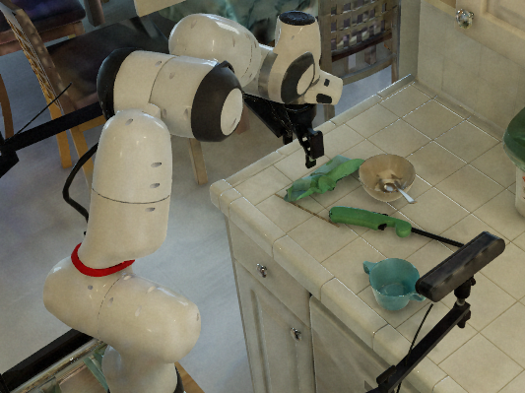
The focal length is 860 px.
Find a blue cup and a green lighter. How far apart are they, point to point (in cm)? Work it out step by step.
Blue cup: pixel (393, 289), depth ≈ 172.0 cm
Green lighter: pixel (358, 214), depth ≈ 185.2 cm
Gap in the image plane ≈ 16.0 cm
Depth gap = 185.2 - 172.0 = 13.2 cm
Total distance = √(gap in the image plane² + depth gap²) = √(16.0² + 13.2²) = 20.7 cm
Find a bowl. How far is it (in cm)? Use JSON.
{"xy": [404, 175], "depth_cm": 192.0}
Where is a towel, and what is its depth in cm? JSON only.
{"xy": [341, 167], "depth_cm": 194.8}
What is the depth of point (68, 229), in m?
3.161
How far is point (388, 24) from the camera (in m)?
3.123
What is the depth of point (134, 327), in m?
1.218
